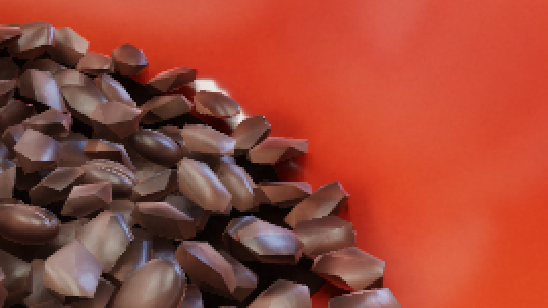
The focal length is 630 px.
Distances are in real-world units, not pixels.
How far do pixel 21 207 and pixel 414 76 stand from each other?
0.219ft

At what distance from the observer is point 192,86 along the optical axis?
0.412 feet

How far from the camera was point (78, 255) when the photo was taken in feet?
0.249

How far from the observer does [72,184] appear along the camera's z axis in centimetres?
9.2

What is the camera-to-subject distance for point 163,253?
0.294 ft

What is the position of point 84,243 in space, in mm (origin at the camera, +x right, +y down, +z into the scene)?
(-24, 11, 80)

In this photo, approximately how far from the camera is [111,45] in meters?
0.127

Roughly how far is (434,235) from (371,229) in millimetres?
10

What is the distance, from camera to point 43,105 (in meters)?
0.105

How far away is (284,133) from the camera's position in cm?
11.8

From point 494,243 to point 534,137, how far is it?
1.6 centimetres

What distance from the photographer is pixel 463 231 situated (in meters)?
0.090

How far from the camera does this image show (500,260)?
8.3 centimetres

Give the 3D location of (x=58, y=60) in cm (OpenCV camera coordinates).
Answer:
(-4.2, -1.8, 12.0)

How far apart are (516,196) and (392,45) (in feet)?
0.125

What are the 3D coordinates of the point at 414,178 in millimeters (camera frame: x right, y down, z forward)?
(22, 4, 101)
